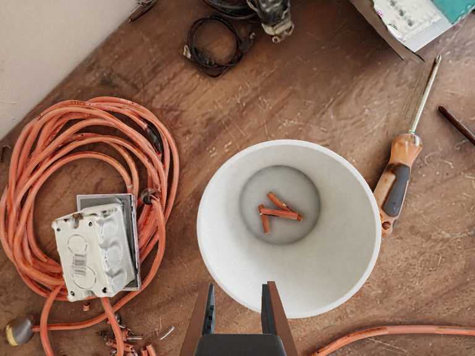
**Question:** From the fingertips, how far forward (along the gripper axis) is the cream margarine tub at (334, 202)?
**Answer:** Around 10.8 centimetres.

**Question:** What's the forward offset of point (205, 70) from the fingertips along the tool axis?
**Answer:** Around 21.0 centimetres.

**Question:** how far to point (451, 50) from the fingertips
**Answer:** Around 34.0 centimetres.

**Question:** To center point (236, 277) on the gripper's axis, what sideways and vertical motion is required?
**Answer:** Left 0.1 centimetres, then down 3.3 centimetres.

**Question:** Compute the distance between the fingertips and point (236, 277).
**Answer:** Around 6.7 centimetres.

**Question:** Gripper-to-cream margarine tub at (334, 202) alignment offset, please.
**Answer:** Right 9.7 centimetres, then up 1.6 centimetres.

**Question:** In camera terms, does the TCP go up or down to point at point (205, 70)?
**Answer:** Up.

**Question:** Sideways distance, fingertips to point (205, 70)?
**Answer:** Left 4.1 centimetres.

